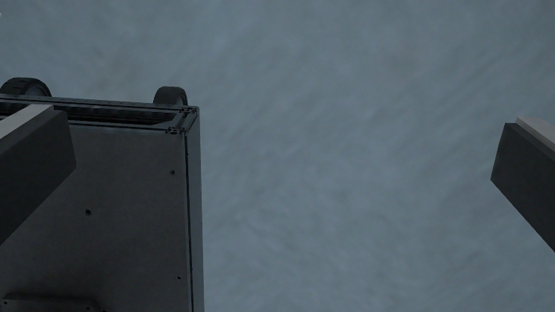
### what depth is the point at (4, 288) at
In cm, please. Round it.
approx. 77 centimeters

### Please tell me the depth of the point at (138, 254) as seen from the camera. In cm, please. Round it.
approx. 72 centimeters

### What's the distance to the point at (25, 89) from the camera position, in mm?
approx. 883 millimeters

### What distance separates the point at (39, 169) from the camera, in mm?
approx. 73 millimeters

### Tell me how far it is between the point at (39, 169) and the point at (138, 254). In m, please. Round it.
approx. 0.70 meters

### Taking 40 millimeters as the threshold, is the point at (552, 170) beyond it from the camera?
yes

